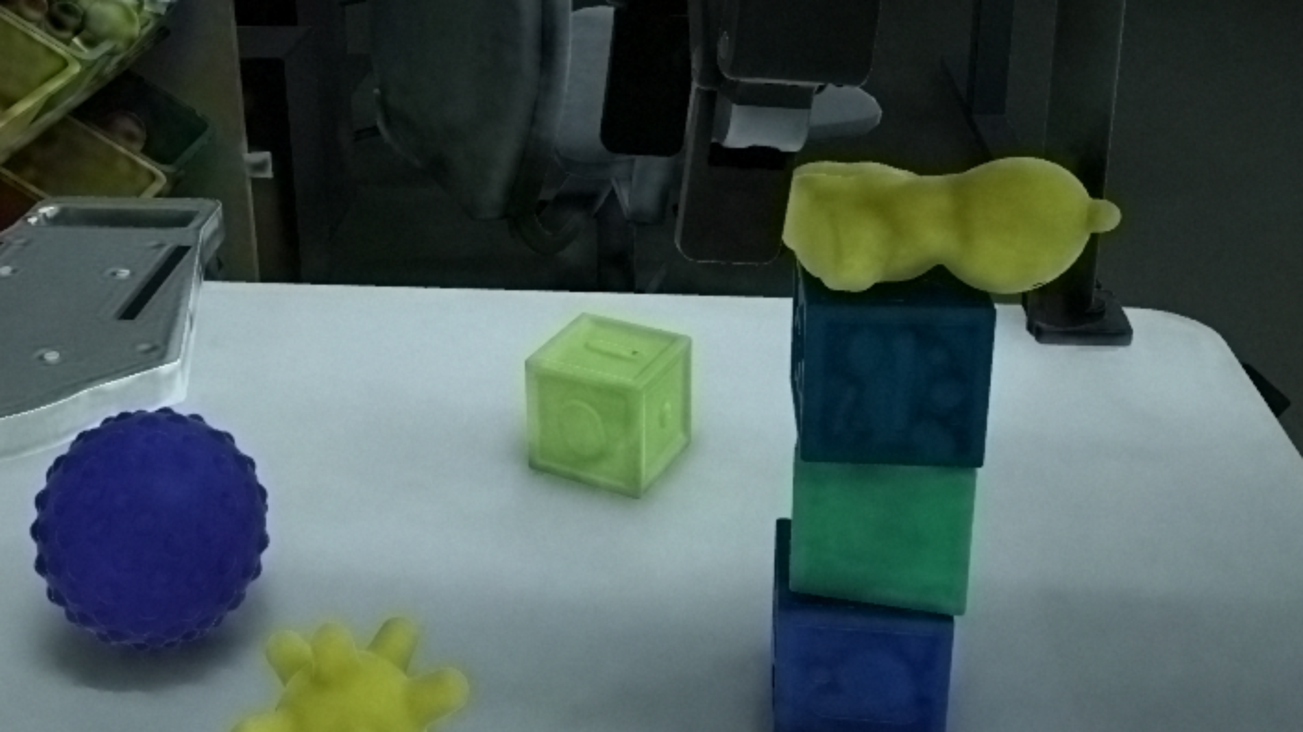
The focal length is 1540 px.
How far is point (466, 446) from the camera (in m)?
0.694
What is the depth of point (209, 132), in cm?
208.8
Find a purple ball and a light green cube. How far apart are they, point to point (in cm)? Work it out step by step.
Purple ball: at (145, 492), depth ≈ 52.8 cm
Light green cube: at (597, 387), depth ≈ 63.7 cm
Gap in the image plane ≈ 16.6 cm
Depth gap = 63.7 - 52.8 = 10.9 cm
Distance = sqrt(gap in the image plane^2 + depth gap^2) = sqrt(16.6^2 + 10.9^2) = 19.9 cm
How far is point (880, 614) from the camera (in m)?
0.482
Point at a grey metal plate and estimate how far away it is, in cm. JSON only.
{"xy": [34, 344], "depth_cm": 76.0}
